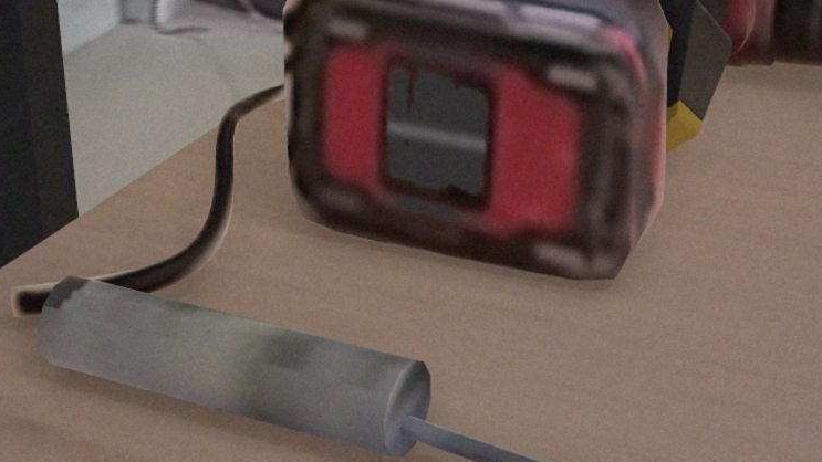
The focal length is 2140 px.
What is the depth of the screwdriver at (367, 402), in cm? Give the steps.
True span ≈ 2.6 cm
Edge pixels: (356, 447), (380, 351)
Span in the image = √((380 - 356)² + (447 - 351)²) = 99 px
Distance from the camera = focal length · true span / span in the image = 2140 · 2.6 / 99 = 56.2 cm
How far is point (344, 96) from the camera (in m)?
0.672
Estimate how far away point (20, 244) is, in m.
1.180
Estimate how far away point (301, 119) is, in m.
0.683
